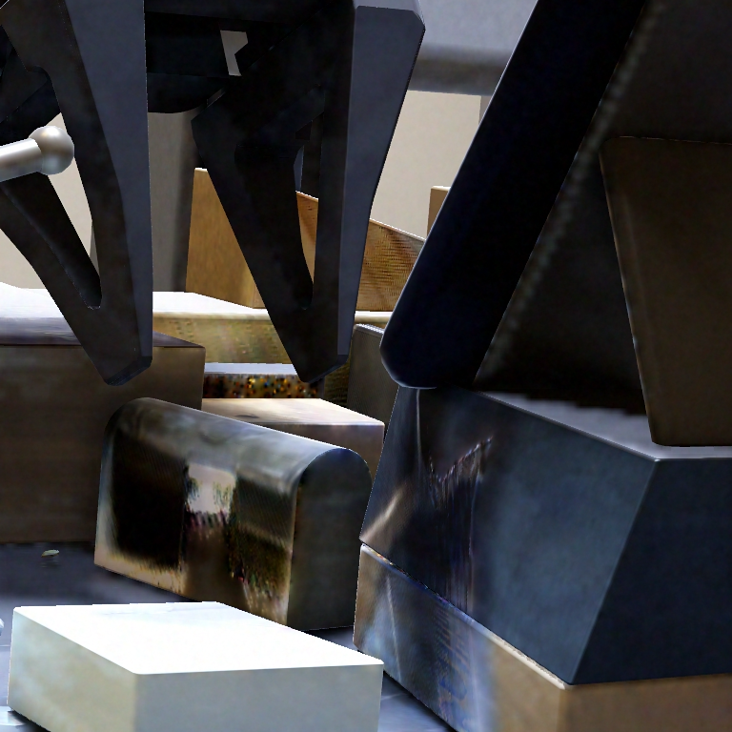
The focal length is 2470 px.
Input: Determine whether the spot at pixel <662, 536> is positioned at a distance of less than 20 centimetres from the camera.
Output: No
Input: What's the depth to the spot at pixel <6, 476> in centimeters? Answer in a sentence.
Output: The distance from the camera to the spot at pixel <6, 476> is 53.8 centimetres.
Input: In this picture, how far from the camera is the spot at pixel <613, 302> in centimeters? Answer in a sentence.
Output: The distance from the camera to the spot at pixel <613, 302> comes out to 43.8 centimetres.
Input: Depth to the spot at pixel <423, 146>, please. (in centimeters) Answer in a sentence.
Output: The distance from the camera to the spot at pixel <423, 146> comes out to 195.5 centimetres.
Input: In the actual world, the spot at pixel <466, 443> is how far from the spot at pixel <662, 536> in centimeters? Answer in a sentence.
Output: The direct distance between the spot at pixel <466, 443> and the spot at pixel <662, 536> works out to 6.1 centimetres.
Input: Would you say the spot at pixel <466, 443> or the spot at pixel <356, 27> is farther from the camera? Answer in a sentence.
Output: Between the spot at pixel <466, 443> and the spot at pixel <356, 27>, the one lying at greater depth is the spot at pixel <356, 27>.
